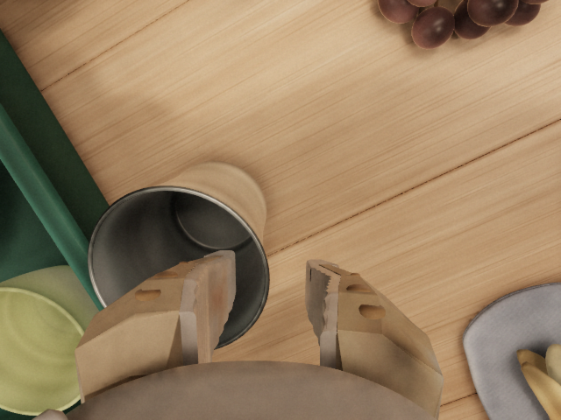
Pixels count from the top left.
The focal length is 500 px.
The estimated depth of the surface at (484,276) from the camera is 12 inches.
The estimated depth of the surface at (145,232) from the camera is 10 inches.
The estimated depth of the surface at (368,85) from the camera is 11 inches.
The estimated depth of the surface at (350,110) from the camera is 11 inches.
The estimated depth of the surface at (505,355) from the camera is 13 inches.
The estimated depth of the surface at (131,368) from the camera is 5 inches.
